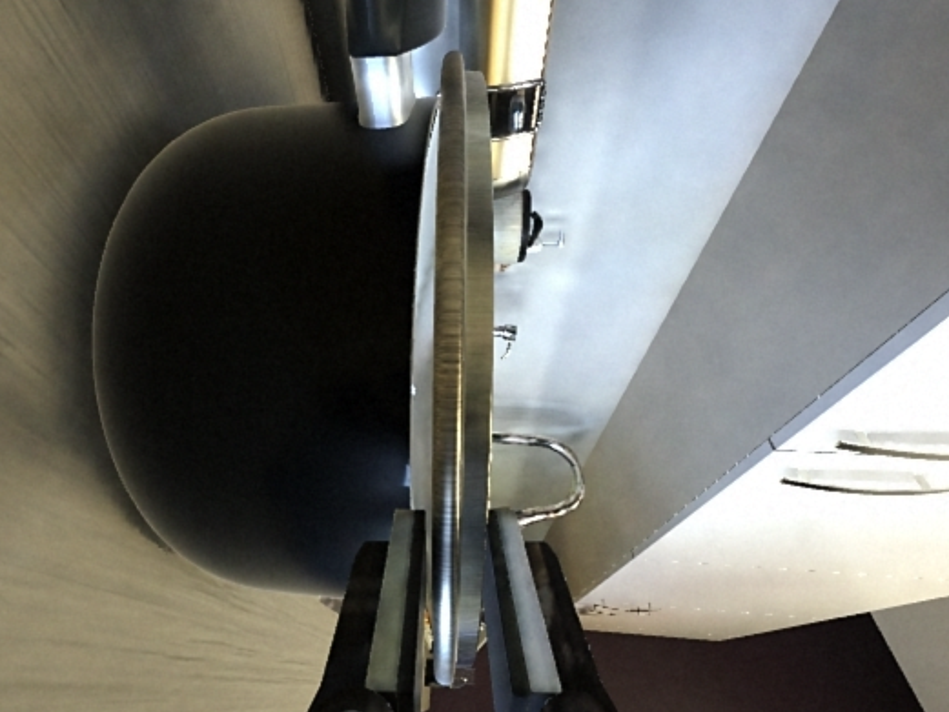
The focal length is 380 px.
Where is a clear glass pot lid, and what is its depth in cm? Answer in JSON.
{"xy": [447, 450], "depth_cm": 7.0}
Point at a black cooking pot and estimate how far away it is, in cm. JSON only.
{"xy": [250, 206], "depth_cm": 10.6}
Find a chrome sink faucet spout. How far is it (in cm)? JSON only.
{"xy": [576, 494], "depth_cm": 81.1}
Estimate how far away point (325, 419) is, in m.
0.101
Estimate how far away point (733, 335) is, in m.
0.547
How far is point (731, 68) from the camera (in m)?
0.451
